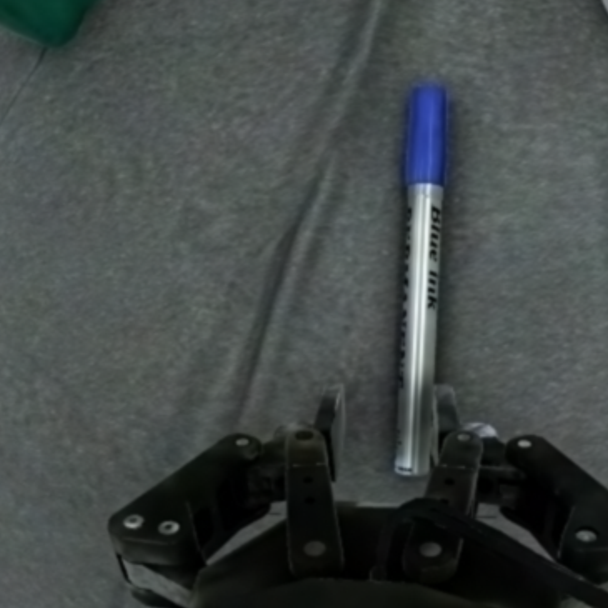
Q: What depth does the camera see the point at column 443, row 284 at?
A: about 9.2 inches
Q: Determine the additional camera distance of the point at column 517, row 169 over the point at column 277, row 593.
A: about 5.5 inches
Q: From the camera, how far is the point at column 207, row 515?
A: about 6.2 inches
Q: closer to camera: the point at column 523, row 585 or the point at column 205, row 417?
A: the point at column 523, row 585
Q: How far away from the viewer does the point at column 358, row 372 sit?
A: about 9.4 inches
